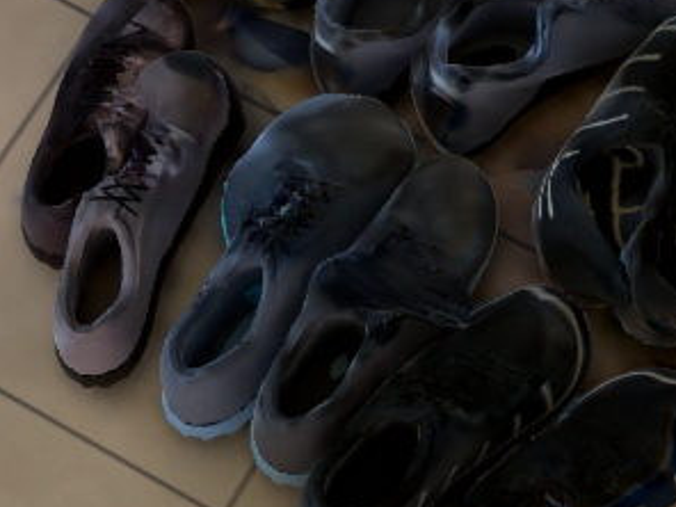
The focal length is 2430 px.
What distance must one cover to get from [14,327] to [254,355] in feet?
0.694

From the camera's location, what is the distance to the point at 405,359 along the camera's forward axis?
177.6cm

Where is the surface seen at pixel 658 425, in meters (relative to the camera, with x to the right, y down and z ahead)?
(0.231, 0.124, 1.753)

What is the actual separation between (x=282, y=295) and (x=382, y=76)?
220 millimetres

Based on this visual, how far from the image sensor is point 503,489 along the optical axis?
5.538 feet

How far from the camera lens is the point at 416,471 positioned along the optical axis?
169.8 centimetres

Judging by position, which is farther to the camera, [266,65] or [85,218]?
[266,65]

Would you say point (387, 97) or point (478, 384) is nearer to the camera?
point (478, 384)

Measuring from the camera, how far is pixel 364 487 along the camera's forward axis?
1.772 meters

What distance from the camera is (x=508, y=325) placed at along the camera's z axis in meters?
1.778

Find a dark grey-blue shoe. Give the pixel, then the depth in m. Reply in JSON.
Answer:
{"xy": [439, 202], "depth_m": 1.820}

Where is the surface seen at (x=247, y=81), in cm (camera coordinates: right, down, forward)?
(-7.1, -13.7, 192.1)

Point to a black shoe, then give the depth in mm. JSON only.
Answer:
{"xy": [387, 478], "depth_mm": 1774}

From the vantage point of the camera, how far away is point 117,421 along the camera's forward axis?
182.6 cm

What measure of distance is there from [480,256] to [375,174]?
0.330 ft

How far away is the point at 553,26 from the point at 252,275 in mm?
294

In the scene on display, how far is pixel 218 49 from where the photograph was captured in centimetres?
193.1

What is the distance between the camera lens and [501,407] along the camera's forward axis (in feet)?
5.735

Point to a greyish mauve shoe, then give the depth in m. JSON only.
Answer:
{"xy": [190, 108], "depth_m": 1.842}

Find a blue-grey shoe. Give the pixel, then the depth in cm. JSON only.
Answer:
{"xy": [471, 108], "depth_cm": 183.4}
